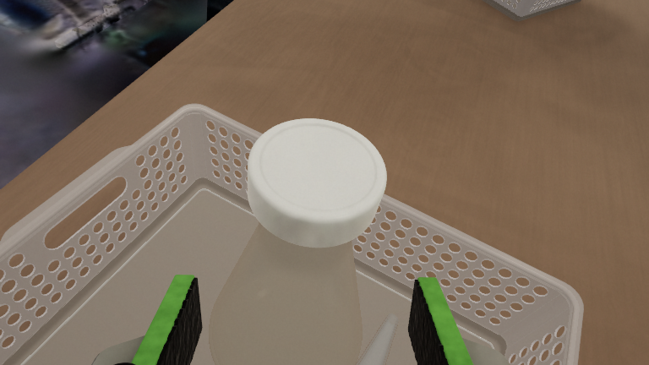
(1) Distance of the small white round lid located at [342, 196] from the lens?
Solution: 15.9 cm
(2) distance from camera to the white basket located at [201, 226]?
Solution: 33.9 cm
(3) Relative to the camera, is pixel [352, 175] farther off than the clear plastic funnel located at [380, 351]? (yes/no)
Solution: No
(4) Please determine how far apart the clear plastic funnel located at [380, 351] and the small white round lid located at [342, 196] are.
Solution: 15.3 cm
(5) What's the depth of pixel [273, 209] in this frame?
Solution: 15.3 cm
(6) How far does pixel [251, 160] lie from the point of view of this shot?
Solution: 16.3 cm
